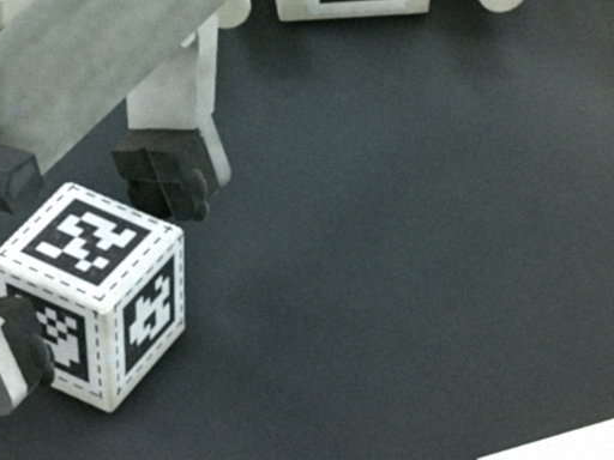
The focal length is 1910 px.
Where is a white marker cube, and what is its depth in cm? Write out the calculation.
Pixel: (104, 322)
Endpoints: (22, 226), (165, 349)
Apparent size = sqrt((165 - 22)^2 + (349 - 226)^2) = 189 px
True size ≈ 4.1 cm
Distance = focal length * true size / apparent size = 1910 * 4.1 / 189 = 41.4 cm
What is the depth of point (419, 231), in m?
0.440
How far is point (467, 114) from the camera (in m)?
0.471
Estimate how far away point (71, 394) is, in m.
0.400
